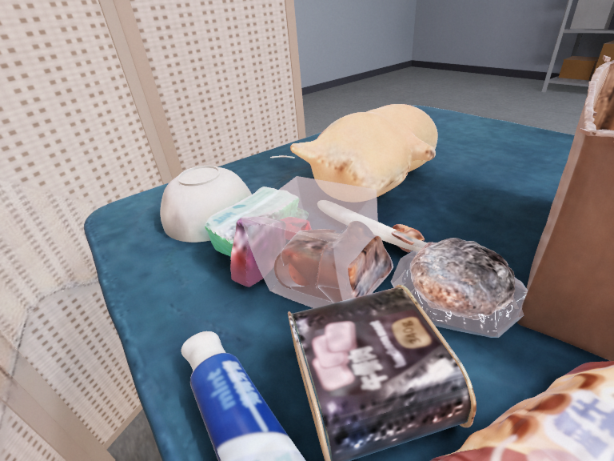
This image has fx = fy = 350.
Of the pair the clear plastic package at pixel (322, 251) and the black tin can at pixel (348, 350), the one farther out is the clear plastic package.
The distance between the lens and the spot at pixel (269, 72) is 102 cm.
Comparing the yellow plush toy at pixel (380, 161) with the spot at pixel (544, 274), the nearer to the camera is the spot at pixel (544, 274).
